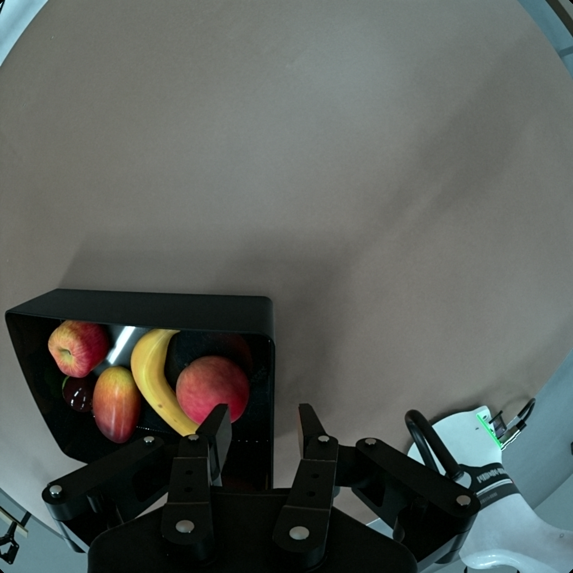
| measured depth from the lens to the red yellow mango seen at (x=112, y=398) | 10.8 inches |
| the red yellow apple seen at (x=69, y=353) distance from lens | 9.8 inches |
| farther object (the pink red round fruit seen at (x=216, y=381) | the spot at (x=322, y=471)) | The pink red round fruit seen at (x=216, y=381) |
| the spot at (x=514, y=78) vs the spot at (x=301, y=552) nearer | The spot at (x=301, y=552) |
